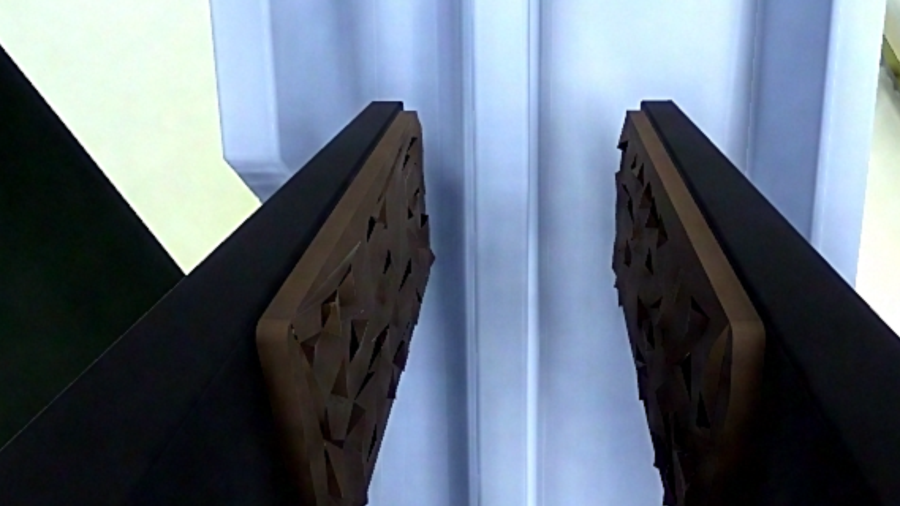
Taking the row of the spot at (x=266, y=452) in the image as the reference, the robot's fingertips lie above it.
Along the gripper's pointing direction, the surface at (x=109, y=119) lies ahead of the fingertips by 0.18 m.
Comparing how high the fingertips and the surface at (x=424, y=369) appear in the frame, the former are higher.
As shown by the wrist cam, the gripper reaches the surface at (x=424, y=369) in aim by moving down.
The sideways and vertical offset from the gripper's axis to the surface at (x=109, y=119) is 0.19 m to the left and 0.05 m down.
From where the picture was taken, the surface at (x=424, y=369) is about 0.12 m away.
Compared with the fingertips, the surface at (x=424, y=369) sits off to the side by 0.02 m to the left.
